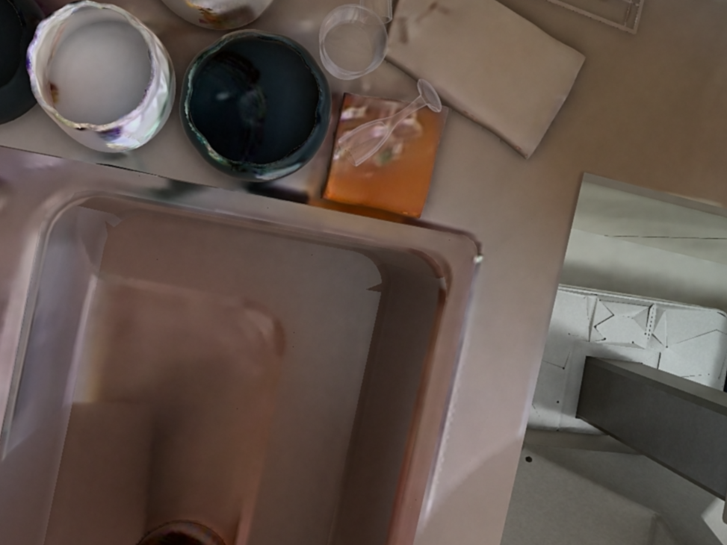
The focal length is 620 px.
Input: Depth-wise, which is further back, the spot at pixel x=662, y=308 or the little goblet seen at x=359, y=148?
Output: spot at pixel x=662, y=308
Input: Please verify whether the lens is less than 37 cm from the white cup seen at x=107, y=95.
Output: No.
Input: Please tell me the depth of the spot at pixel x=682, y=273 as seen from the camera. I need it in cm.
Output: 150
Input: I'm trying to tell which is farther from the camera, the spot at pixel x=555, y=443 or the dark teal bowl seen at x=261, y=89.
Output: spot at pixel x=555, y=443
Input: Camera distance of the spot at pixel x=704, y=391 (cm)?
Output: 96
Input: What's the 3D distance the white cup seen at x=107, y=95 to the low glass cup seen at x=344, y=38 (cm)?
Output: 19
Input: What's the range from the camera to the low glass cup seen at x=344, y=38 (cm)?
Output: 50
